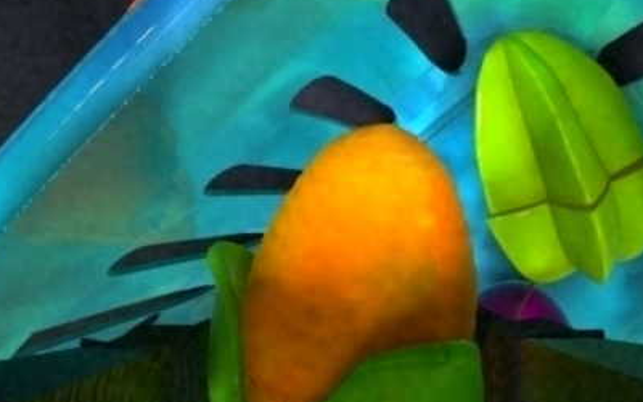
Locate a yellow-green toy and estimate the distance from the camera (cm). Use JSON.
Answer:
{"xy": [553, 124], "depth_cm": 16.4}

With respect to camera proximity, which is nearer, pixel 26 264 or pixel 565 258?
pixel 26 264

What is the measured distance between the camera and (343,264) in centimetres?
8.7

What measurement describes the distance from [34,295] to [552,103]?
0.438 feet

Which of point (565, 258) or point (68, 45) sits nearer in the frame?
point (565, 258)

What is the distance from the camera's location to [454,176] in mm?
219

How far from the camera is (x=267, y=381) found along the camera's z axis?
9.5 cm

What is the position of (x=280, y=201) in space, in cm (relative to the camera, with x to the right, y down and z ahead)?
(-1.3, 0.0, 21.0)

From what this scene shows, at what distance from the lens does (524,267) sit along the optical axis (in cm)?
19.0

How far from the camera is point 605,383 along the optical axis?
0.07m

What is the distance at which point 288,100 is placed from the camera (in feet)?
0.48

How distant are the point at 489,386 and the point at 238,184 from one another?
0.503 feet

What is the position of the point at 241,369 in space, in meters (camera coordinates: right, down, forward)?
(-0.012, 0.025, 0.098)

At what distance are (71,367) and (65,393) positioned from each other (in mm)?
10

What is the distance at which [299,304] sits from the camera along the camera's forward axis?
89mm

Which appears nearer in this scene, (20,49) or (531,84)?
(531,84)

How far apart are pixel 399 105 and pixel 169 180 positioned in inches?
3.22

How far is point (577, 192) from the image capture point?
0.17 meters
